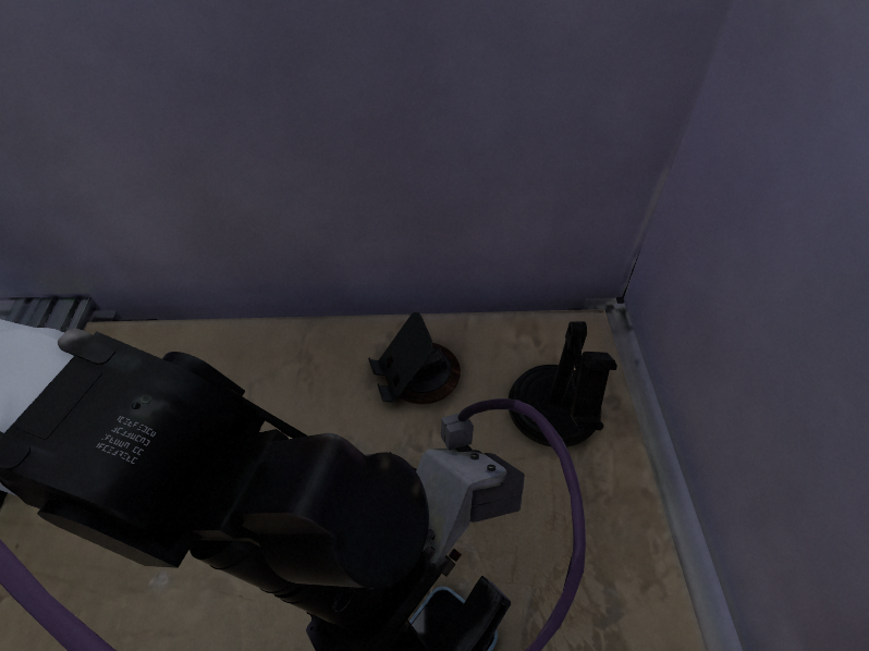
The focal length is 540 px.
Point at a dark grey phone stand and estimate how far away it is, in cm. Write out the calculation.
Pixel: (427, 378)
Edge pixels: (390, 344), (438, 401)
Size in pixels = sqrt((438 - 390)**2 + (401 - 344)**2) = 75 px
True size ~ 9.3 cm
Distance = focal length * true size / size in pixels = 540 * 9.3 / 75 = 67.0 cm
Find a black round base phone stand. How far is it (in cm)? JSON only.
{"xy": [549, 384], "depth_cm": 66.3}
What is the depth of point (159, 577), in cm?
52.8
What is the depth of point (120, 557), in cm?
53.7
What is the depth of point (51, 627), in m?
0.173
